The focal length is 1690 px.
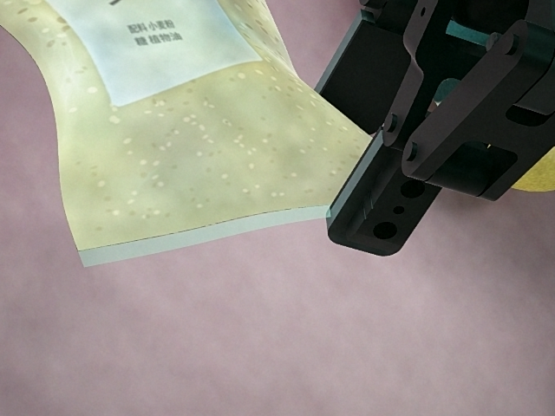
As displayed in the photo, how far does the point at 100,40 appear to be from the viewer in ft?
1.490

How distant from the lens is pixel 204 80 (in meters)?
0.458

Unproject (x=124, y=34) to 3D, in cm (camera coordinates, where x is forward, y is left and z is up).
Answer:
(45.8, 4.1, 4.7)

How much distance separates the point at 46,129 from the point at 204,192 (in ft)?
0.529

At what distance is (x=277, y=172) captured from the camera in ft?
1.496

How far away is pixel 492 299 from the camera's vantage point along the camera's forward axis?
2.332ft

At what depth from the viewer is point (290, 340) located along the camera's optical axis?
62.7cm

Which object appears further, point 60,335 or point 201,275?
point 201,275

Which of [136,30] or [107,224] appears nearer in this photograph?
[107,224]

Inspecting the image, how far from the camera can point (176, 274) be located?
1.973 ft

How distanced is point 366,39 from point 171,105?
6.5 cm

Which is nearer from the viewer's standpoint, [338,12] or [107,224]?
[107,224]

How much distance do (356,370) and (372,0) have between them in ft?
0.691

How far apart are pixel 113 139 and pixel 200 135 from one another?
2.5cm

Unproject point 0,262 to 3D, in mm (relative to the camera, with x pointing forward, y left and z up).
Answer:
(553, 91, -18)

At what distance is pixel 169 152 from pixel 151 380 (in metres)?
0.160

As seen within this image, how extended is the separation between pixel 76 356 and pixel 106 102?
5.69 inches

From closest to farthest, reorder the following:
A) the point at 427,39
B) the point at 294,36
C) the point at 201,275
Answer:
the point at 427,39 < the point at 201,275 < the point at 294,36

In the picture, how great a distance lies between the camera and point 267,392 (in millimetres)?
611

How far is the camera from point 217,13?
1.561ft

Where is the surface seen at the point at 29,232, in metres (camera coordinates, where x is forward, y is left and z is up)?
(0.565, 0.083, -0.008)

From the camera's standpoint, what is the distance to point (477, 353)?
2.276ft

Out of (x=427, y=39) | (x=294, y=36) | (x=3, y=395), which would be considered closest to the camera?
(x=427, y=39)
